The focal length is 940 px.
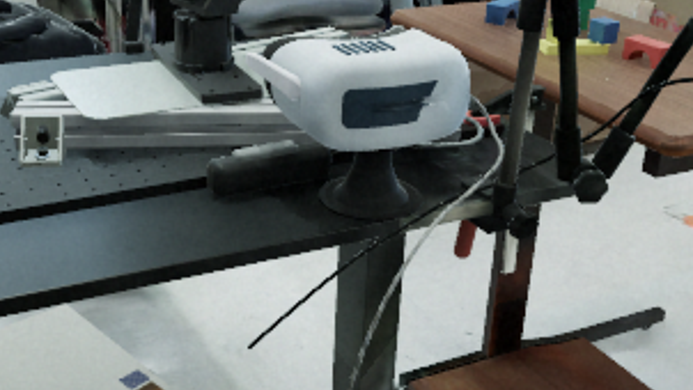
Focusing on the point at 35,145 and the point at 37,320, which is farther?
the point at 37,320

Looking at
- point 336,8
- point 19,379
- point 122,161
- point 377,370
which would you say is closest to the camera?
point 122,161

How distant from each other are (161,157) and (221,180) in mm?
100

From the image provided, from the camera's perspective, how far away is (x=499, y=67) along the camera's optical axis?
125.0 cm

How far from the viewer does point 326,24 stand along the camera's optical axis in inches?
91.41

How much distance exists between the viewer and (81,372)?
5.272ft

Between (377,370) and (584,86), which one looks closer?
(584,86)

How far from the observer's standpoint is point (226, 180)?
87.0cm

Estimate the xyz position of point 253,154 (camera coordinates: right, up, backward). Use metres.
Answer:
(-0.088, 0.038, -0.883)

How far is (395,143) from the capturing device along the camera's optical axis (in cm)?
82.8

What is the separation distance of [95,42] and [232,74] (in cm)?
122.9

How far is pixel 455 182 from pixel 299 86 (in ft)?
0.718

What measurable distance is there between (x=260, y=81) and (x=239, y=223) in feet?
0.800

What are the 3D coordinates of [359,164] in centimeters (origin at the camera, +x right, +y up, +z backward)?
(1.2, 2.9, -87.1)

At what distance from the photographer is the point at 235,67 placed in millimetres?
1037

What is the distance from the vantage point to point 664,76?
847 millimetres

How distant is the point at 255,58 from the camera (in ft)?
2.847
